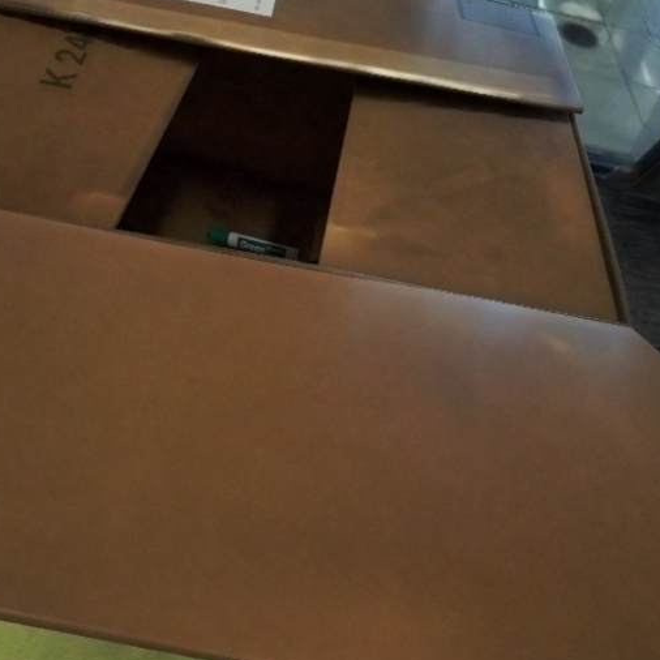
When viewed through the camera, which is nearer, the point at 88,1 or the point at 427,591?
the point at 427,591

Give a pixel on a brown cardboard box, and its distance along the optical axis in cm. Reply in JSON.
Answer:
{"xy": [110, 81], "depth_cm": 28.1}

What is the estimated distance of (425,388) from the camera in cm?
15.4

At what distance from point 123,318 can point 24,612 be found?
0.100 m

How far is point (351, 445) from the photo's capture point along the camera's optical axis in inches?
4.82

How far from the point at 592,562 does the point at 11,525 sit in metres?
0.141

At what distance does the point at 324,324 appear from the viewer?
6.94 inches

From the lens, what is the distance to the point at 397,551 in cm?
9.8

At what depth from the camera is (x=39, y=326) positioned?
135 mm

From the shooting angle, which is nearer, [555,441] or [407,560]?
[407,560]

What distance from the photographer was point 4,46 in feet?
0.883

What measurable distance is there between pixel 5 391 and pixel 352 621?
111mm

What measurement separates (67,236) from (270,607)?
0.630 feet

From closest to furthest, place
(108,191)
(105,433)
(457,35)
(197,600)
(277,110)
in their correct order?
(197,600) → (105,433) → (108,191) → (457,35) → (277,110)

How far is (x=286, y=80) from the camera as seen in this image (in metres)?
0.484

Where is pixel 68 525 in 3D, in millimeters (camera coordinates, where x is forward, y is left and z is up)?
(84, 59, -44)

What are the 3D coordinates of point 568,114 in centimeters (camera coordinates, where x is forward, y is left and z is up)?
(34.9, -18.8, 17.1)

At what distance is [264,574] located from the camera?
0.283 feet
